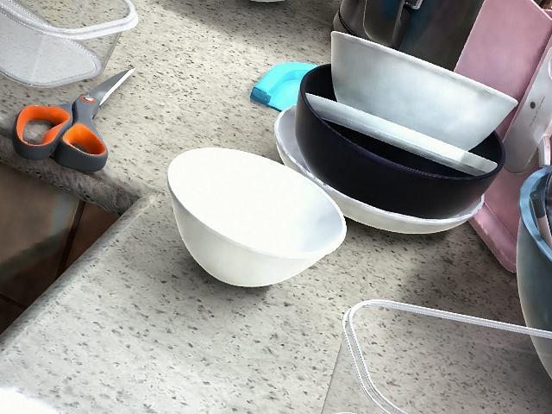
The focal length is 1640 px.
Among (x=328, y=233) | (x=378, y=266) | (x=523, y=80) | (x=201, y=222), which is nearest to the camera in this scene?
(x=201, y=222)

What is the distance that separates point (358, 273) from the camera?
1.202 metres

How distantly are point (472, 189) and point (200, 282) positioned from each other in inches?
9.21

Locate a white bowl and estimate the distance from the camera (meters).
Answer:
[290,228], 1.163 meters

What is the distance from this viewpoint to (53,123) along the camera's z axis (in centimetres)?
124.2

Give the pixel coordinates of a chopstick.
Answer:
(538, 199)

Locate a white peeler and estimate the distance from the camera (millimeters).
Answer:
[532, 115], 1274 millimeters

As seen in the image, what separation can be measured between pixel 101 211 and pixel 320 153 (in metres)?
0.177

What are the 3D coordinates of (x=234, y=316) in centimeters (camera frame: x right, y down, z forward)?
(-2.8, 7.4, 109.7)

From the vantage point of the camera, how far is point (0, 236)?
4.254 feet

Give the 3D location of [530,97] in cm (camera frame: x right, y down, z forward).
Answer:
(19.8, -8.5, 127.6)

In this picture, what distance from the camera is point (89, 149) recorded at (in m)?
1.220

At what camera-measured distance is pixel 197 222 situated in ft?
3.503

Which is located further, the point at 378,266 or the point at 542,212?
the point at 378,266

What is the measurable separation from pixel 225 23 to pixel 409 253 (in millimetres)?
362

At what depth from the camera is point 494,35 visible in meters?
1.352

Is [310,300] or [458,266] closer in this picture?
[310,300]

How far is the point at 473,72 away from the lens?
137.5 cm

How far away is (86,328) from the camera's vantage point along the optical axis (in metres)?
1.030

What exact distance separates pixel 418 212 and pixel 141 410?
332 mm

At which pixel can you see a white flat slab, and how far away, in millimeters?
[450,159], 1201 millimeters
